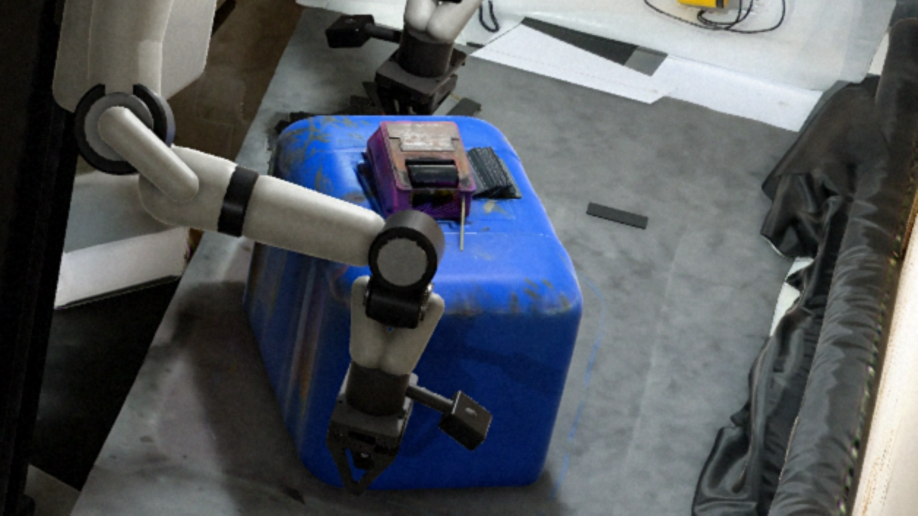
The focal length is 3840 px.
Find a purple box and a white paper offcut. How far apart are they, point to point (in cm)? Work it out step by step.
Purple box: at (405, 173), depth: about 373.2 cm
White paper offcut: at (534, 50), depth: about 450.7 cm
Difference in the image plane: about 21.5 cm
Depth difference = 450.7 - 373.2 = 77.5 cm
Total distance = sqrt(difference in the image plane^2 + depth difference^2) = sqrt(21.5^2 + 77.5^2) = 80.4 cm
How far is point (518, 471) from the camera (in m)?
3.795
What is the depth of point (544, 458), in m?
3.809
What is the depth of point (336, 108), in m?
4.327
